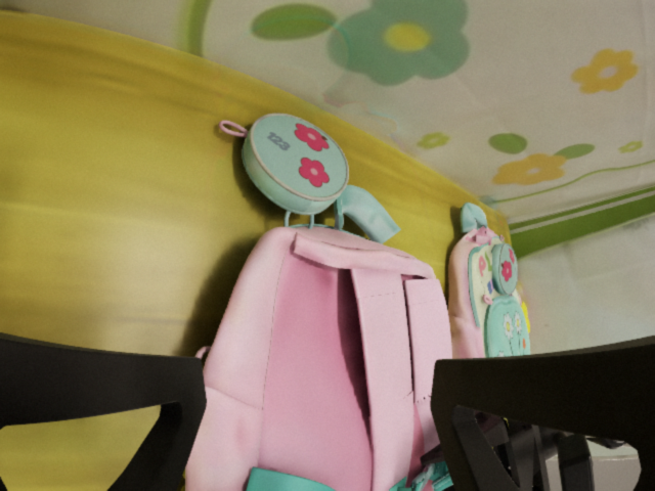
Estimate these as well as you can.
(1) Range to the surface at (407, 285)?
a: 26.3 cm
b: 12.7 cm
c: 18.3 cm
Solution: a
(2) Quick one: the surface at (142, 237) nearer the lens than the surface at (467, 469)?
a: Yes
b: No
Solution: b
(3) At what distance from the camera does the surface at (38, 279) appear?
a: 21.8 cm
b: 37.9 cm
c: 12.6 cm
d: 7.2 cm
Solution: c
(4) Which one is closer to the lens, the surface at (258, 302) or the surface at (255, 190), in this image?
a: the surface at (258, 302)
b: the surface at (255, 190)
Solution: a
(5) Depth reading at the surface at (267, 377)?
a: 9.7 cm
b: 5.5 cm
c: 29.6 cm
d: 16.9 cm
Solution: d
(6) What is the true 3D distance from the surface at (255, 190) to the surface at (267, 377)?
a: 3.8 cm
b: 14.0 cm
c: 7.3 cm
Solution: b
